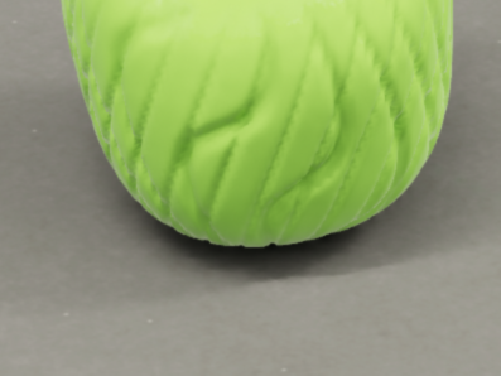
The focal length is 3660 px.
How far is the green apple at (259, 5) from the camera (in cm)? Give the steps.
Real span ~ 6.5 cm
Edges: (61, 5), (452, 5)
Apparent span = 452 - 61 = 391 px
Depth = focal length * real span / apparent span = 3660 * 6.5 / 391 = 60.8 cm
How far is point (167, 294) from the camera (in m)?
0.621
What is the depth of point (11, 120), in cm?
67.0
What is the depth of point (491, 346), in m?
0.608
